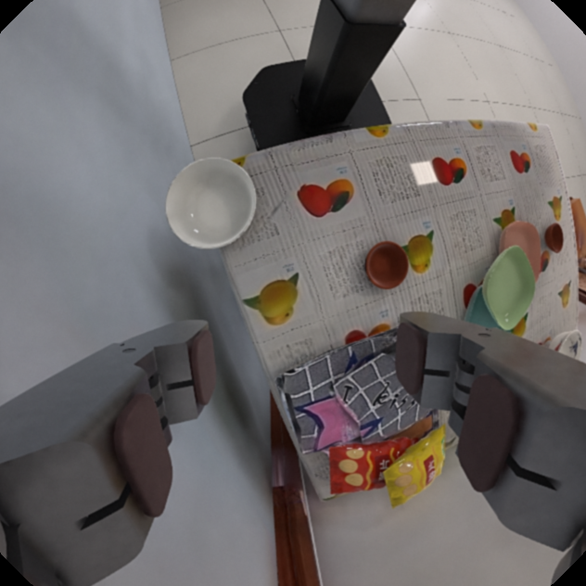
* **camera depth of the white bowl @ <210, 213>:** 15 inches
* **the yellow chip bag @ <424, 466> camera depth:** 15 inches
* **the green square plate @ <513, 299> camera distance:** 17 inches
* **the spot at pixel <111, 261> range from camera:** 12 inches
